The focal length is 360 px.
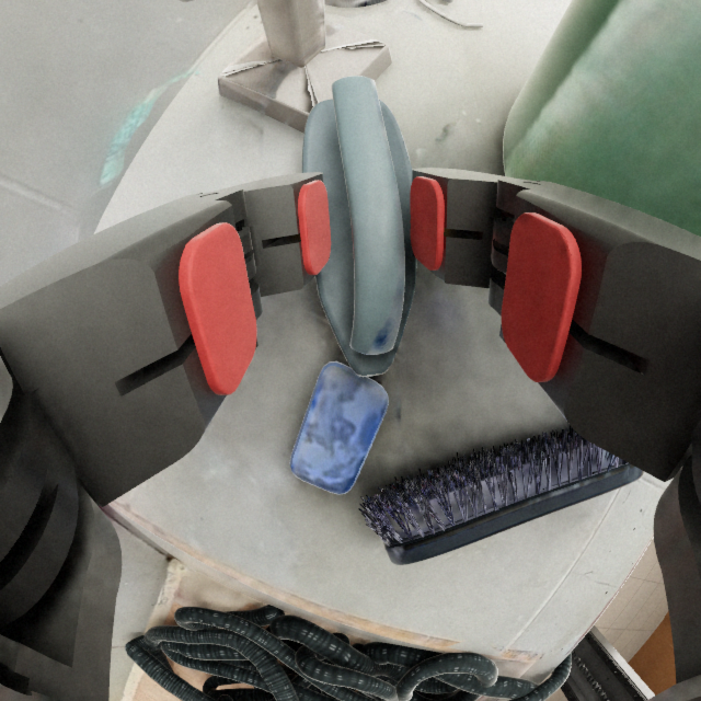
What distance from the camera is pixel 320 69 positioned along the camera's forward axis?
0.19 meters

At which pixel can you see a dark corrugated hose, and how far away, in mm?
(148, 662), 259 mm

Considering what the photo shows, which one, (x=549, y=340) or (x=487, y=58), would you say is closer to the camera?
(x=549, y=340)

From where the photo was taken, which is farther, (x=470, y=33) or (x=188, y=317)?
(x=470, y=33)

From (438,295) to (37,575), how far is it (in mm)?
226

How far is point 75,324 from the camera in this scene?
1.69 inches

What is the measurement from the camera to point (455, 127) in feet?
0.72

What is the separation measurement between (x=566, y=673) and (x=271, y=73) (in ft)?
1.95

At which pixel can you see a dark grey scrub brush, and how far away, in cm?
(560, 481), 17.9 cm

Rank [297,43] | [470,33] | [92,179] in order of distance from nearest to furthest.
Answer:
[297,43]
[92,179]
[470,33]

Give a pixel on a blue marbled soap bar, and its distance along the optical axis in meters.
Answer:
(342, 421), 0.202 meters

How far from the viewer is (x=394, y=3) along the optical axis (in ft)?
0.70

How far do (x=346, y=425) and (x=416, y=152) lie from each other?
18.3cm

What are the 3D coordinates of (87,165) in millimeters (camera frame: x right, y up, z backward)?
(-175, 123, -176)

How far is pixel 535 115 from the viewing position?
0.16 metres

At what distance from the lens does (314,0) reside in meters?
0.14

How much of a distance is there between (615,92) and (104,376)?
7.00 inches

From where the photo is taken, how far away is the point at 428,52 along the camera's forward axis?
0.710 feet

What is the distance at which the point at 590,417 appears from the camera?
0.06 m

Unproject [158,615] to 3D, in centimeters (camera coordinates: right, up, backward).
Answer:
(-22.9, -31.5, -31.1)
